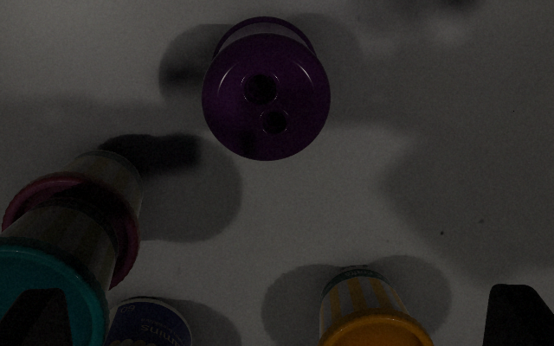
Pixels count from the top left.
The distance from the camera to pixel (321, 73) is 22 cm.
The distance from the camera to pixel (421, 303) is 32 cm.
Straight-line distance, pixel (321, 73) to pixel (421, 303): 15 cm.
Of pixel (105, 173) and pixel (279, 213), the one sitting further away is pixel (279, 213).
From the look of it, pixel (543, 280) is 32 cm from the camera.
The scene depth at pixel (210, 204) is 30 cm.
Seen from the camera, pixel (88, 18) lies at a depth of 27 cm.
